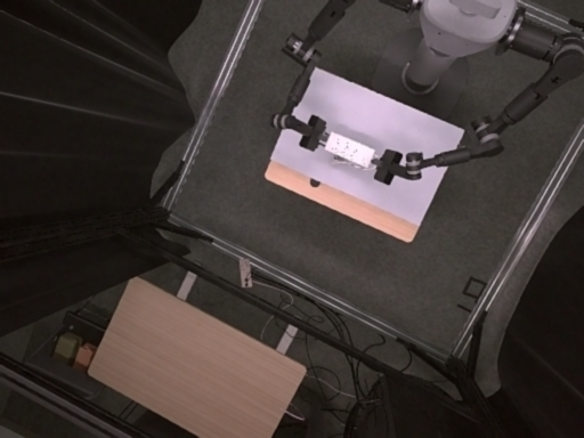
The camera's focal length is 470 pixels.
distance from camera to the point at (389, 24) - 283cm
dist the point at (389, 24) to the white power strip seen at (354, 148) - 113cm
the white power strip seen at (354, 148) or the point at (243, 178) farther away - The point at (243, 178)
